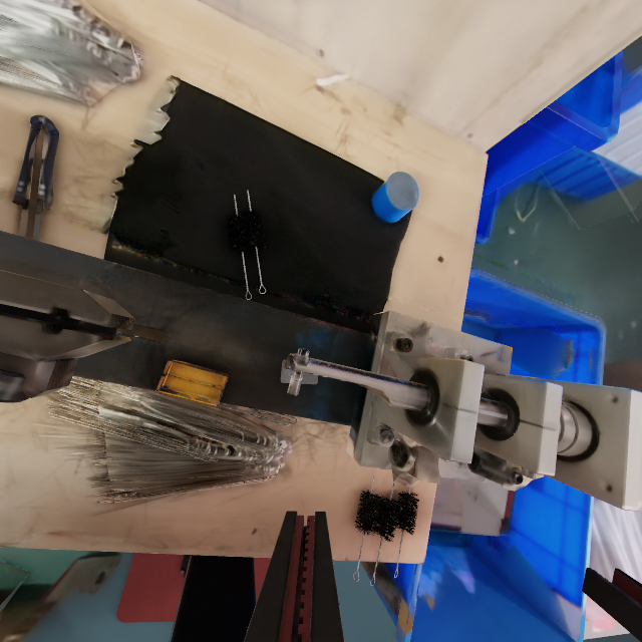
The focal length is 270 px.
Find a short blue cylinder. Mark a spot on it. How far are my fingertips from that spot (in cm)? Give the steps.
Where the fingertips would meet: at (305, 544), depth ≈ 11.0 cm
Short blue cylinder: at (387, 209), depth ≈ 33.8 cm
Ahead = object depth − fingertip depth = 33.8 − 11.0 = 22.8 cm
Right of the fingertips ≈ 9.0 cm
Down from the fingertips ≈ -23.3 cm
Distance = √(ahead² + right² + down²) = √(22.8² + 9.0² + (-23.3)²) = 33.8 cm
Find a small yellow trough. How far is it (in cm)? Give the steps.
Position in the image: (208, 380)
Edge pixels: (164, 374), (223, 391)
Apparent size = √((223 − 164)² + (391 − 374)²) = 61 px
Actual size ≈ 5.2 cm
Distance = focal length × actual size ÷ apparent size = 270 × 5.2 ÷ 61 = 23.0 cm
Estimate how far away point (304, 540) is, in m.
0.11
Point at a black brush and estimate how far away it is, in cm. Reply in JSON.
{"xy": [389, 505], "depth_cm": 32.5}
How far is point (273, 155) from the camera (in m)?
0.33
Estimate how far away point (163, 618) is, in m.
0.79
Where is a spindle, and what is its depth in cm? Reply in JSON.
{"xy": [420, 392], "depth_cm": 18.2}
